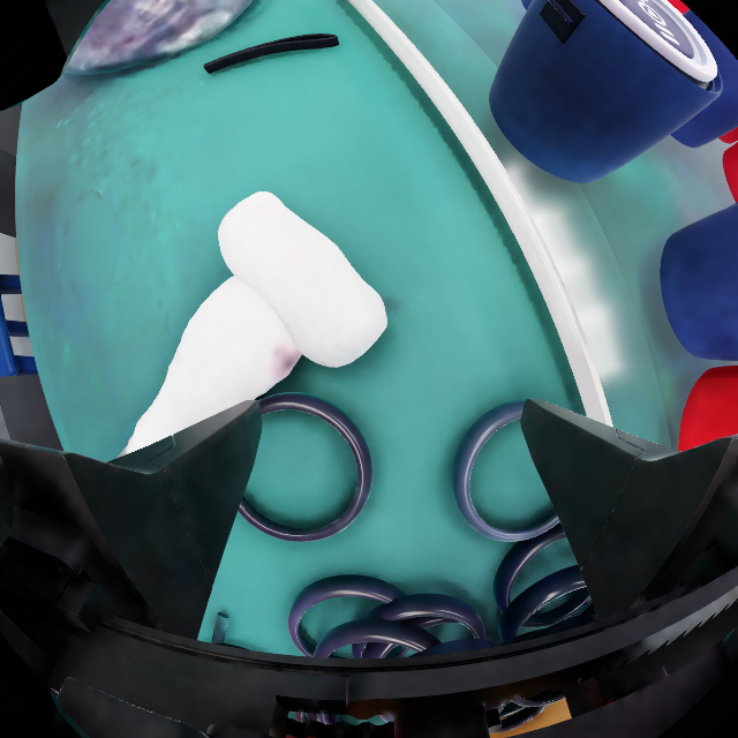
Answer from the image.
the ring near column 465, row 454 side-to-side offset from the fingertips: 4.0 centimetres to the right
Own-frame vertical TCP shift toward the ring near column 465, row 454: Down
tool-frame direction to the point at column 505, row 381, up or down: Down
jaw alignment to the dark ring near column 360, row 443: 1.2 centimetres to the left, 3.9 centimetres down
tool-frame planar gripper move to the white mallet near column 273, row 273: 4.6 centimetres to the left, 4.0 centimetres up
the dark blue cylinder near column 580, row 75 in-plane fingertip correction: 7.1 centimetres to the right, 12.6 centimetres up
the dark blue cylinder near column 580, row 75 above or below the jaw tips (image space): Above
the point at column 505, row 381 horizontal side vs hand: Right
